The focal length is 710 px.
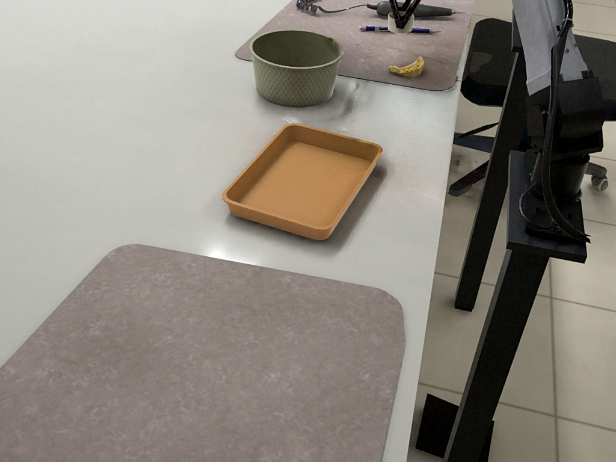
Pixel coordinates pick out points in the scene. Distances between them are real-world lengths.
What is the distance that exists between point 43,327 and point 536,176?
0.626 meters

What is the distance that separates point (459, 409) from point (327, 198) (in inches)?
20.96

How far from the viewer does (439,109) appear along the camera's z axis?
1.155 meters

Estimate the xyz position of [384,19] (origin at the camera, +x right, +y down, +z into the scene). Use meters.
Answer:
(0.156, -0.430, 1.442)

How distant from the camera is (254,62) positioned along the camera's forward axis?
44.34 inches

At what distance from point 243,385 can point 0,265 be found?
0.327 metres

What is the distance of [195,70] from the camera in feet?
3.998

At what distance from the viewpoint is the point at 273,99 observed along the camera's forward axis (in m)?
1.132

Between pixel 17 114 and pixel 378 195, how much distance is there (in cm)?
55.8

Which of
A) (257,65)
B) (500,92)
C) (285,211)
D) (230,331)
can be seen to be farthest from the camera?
(500,92)

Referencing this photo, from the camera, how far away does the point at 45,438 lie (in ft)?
2.052

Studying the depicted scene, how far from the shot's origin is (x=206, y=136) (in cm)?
104.8

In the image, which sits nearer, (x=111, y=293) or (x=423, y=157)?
(x=111, y=293)

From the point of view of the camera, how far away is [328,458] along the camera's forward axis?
626 millimetres

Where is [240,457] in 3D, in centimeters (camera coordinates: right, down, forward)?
(-5.9, 19.8, 62.1)

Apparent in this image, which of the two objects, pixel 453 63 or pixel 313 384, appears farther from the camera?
pixel 453 63

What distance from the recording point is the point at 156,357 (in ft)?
2.316
